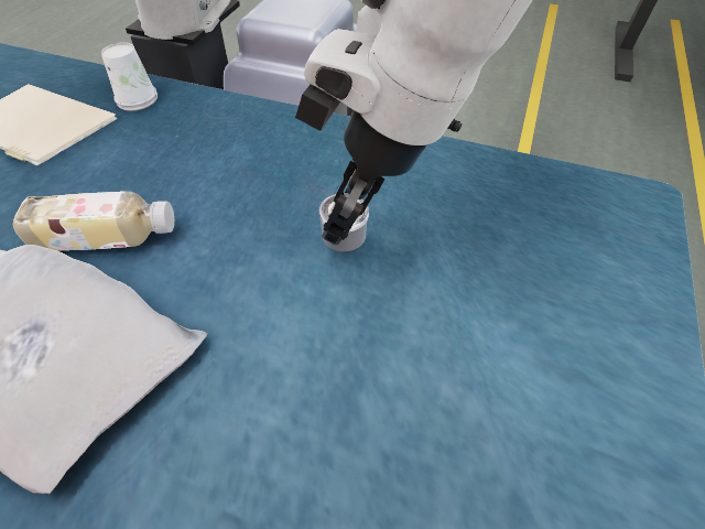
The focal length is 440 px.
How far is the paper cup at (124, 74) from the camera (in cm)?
71.7
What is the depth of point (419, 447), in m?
0.416
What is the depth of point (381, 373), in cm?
46.3
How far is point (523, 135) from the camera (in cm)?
191.4
